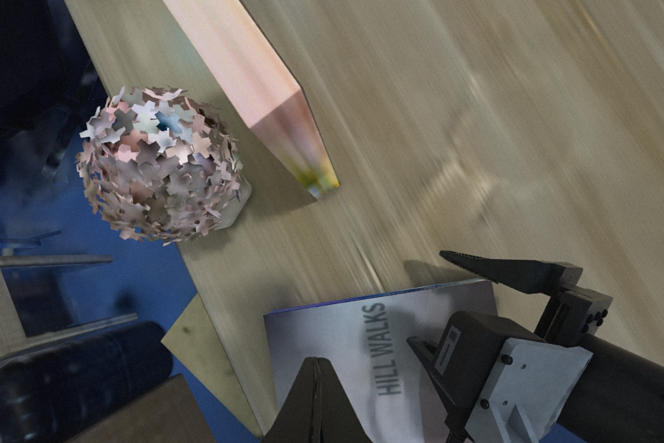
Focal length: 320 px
Q: Next target the potted pink flower: what gripper-frame move gets the fingertips there, in cm?
A: 11.7 cm left, 3.8 cm up, 14.8 cm forward.
Q: What planar nudge makes the fingers point straight at the book @ (216, 34), in cm?
A: 4.6 cm left, 10.1 cm up.
Q: In the image from the wrist camera, what shift lines the gripper up on the surface at (416, 441), in cm?
A: 10.0 cm right, 21.9 cm down.
